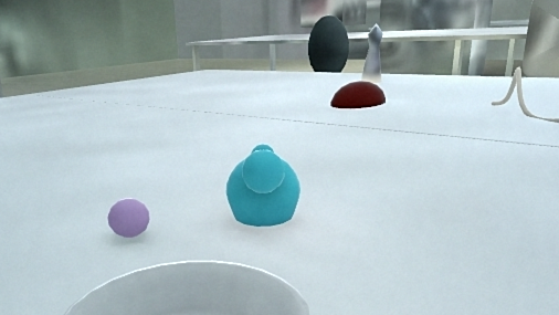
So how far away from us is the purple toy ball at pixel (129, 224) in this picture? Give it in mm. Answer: 325 mm.
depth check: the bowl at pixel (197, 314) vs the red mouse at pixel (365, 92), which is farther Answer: The red mouse.
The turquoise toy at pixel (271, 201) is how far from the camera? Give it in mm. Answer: 332 mm.
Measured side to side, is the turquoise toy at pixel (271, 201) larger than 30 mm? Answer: Yes.
